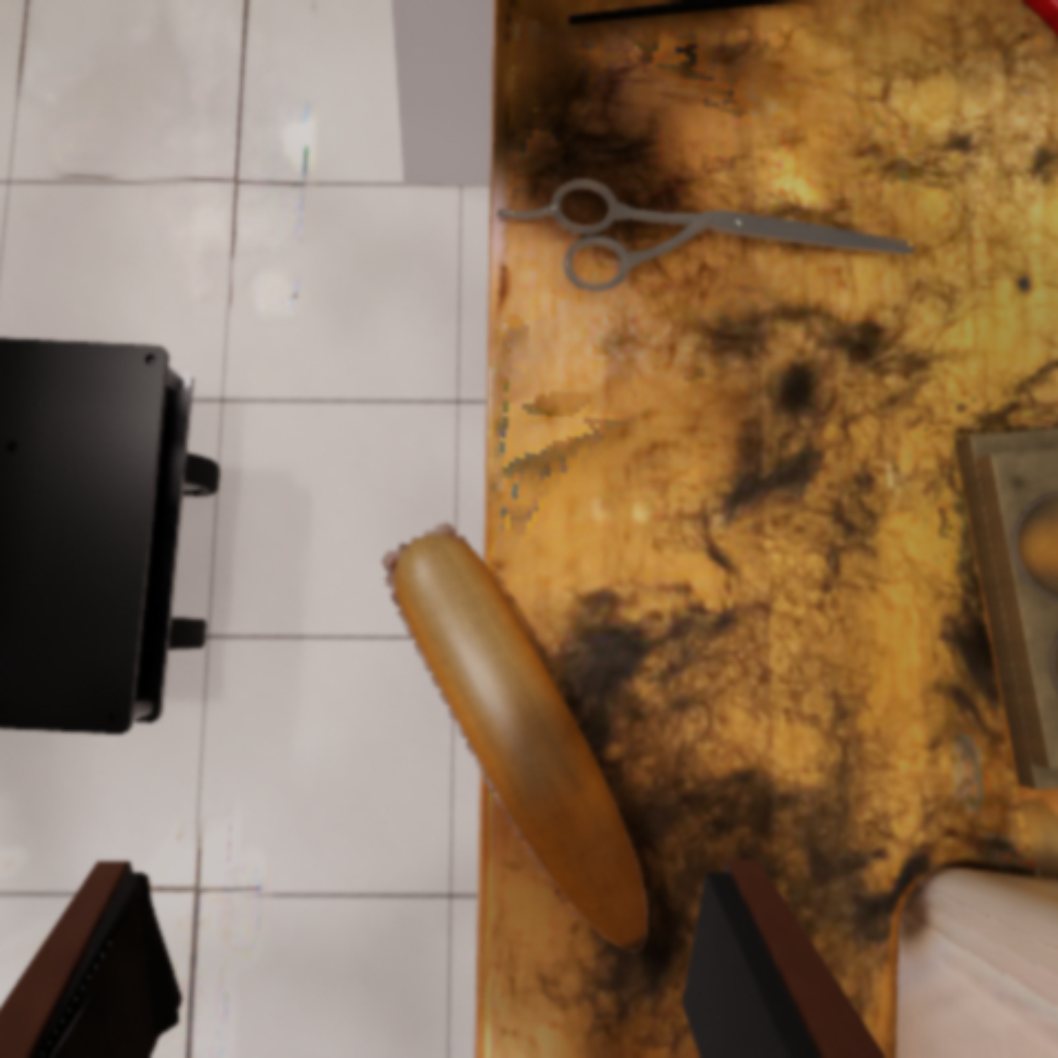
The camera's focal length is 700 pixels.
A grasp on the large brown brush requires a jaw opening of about 0.034 metres.
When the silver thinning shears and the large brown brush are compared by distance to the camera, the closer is the large brown brush.
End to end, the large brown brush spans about 0.146 metres.
